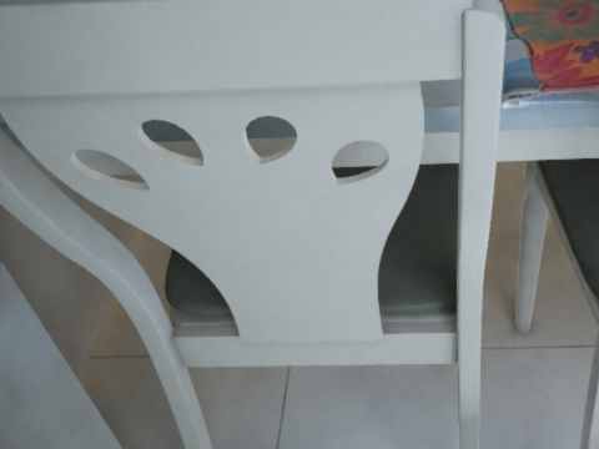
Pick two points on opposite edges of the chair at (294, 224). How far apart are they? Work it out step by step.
True size ≈ 37.4 cm
Edge pixels: (24, 224), (490, 224)
Size in pixels = 490 - 24 = 466 px
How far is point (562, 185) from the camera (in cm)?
92.9
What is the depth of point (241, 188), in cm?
54.7
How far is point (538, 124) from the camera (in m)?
0.610
